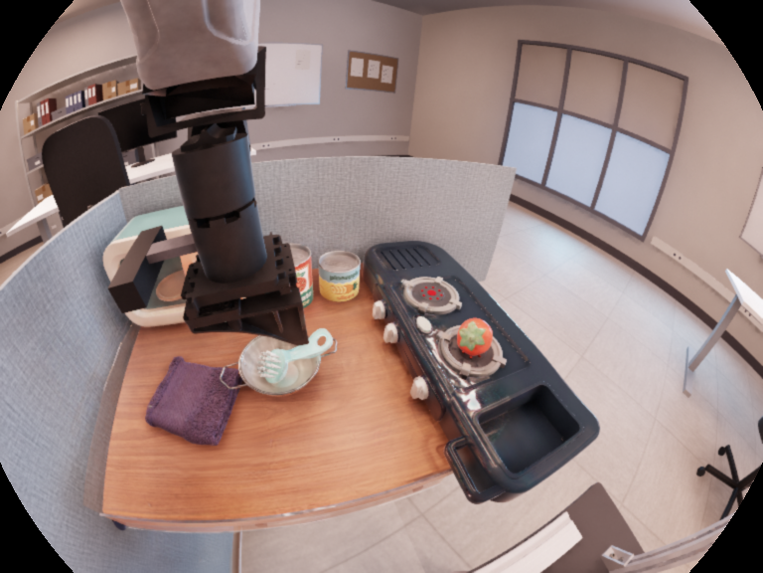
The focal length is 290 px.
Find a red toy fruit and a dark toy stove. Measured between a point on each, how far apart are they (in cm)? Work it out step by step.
Red toy fruit: at (472, 339), depth ~ 29.6 cm
Dark toy stove: at (503, 391), depth ~ 28.0 cm
Gap across the image ~ 6.6 cm
Depth gap = 29.6 - 28.0 = 1.6 cm
Straight-line distance = sqrt(gap across the image**2 + depth gap**2) = sqrt(6.6**2 + 1.6**2) = 6.8 cm
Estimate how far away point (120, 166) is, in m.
0.708
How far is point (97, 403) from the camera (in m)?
0.249
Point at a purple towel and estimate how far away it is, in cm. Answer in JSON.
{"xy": [190, 405], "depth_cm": 26.0}
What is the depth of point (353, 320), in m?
0.419
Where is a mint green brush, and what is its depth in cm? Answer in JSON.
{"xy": [282, 357], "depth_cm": 31.0}
